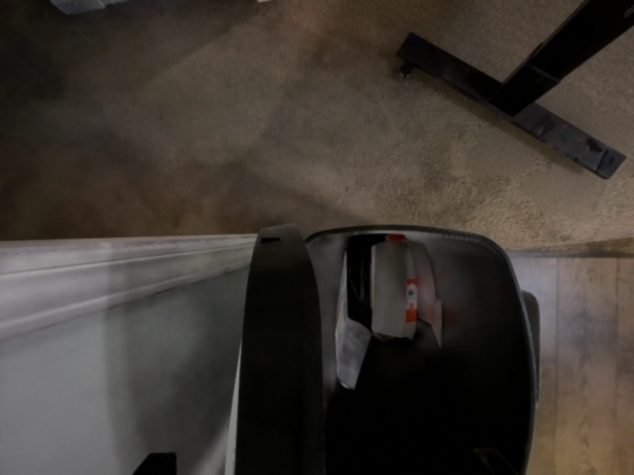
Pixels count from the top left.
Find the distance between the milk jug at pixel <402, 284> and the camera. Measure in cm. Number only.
62.6
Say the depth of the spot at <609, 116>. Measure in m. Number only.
0.772
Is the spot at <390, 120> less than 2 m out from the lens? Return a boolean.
true
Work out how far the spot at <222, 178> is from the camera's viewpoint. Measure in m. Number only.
0.984
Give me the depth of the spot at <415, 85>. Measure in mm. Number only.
861
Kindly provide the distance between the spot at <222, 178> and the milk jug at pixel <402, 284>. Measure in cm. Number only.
72.8
